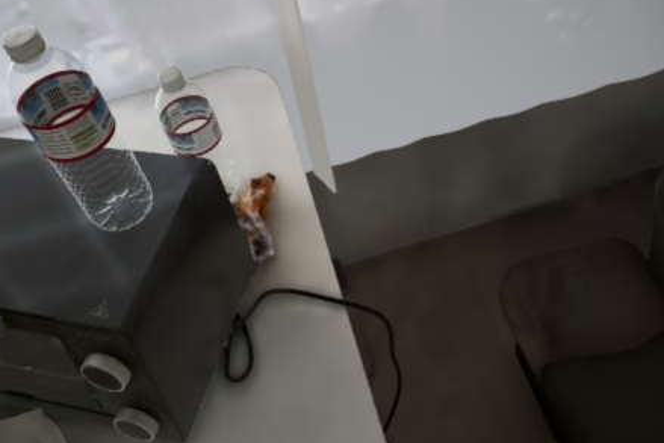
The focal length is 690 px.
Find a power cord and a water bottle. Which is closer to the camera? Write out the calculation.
Power cord: pixel (398, 372), depth ≈ 95.8 cm
Water bottle: pixel (71, 100), depth ≈ 52.2 cm
Compare the depths: 52.2 < 95.8
Closer to the camera: water bottle
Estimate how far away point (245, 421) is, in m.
0.728
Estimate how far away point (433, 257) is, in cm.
171.1
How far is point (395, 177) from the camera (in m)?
1.536
